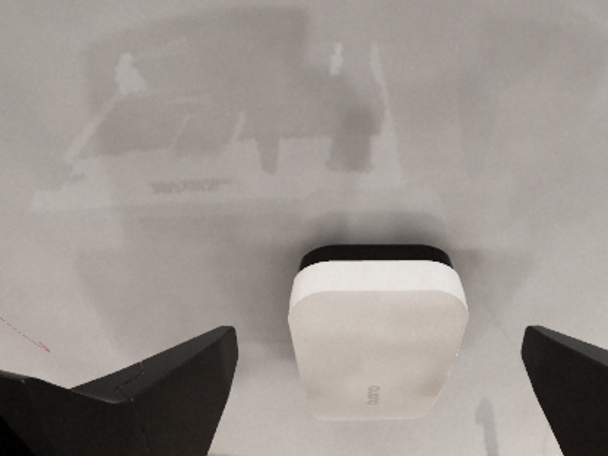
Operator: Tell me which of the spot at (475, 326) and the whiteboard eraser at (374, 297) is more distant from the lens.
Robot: The farther one is the spot at (475, 326).
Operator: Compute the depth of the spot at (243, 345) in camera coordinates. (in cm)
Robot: Close to 19.7 cm.
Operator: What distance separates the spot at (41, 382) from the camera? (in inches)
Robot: About 1.6 in from the camera.
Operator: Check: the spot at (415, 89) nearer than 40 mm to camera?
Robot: No
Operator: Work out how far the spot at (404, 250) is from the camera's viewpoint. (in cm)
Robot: About 12.8 cm from the camera.
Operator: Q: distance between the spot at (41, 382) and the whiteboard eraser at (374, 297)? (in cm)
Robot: About 9.4 cm, straight-line.
